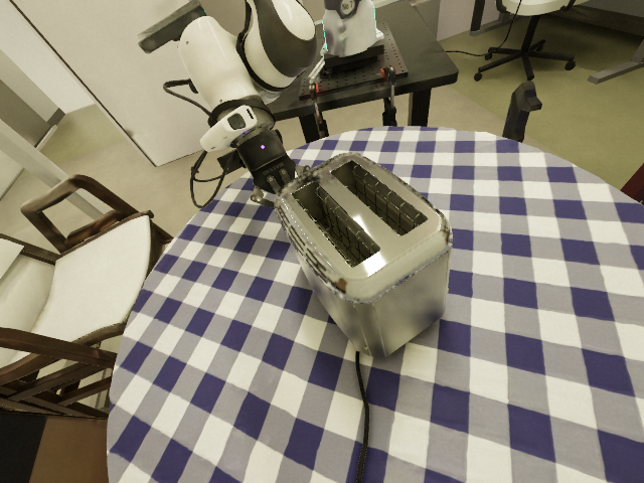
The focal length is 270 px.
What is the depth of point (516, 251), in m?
0.426
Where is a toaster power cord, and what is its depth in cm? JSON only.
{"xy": [362, 460], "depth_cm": 30.8}
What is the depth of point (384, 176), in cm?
31.9
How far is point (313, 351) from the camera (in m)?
0.401
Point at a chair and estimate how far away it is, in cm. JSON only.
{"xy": [133, 247], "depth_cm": 90.0}
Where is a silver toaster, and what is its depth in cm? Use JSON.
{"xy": [389, 277], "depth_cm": 24.7}
